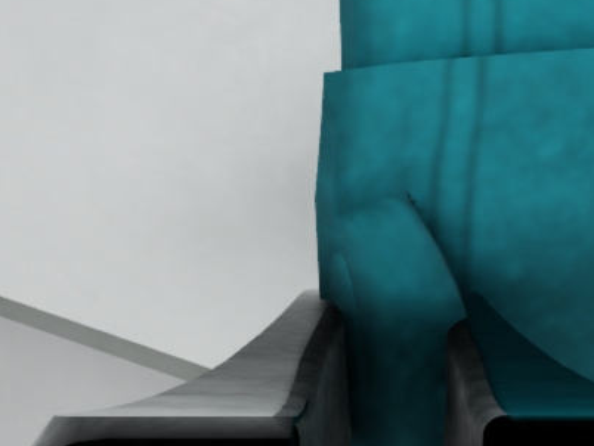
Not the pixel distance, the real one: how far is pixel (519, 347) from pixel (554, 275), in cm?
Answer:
Roughly 2.7 centimetres
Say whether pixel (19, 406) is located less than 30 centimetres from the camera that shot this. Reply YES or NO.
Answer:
NO
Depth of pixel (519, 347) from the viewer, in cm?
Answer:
Roughly 14.0 centimetres
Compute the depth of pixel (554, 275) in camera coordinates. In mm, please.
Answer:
Roughly 165 millimetres
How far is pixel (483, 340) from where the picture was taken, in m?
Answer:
Roughly 0.143 metres
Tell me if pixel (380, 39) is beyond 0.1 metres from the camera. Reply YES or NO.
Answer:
YES
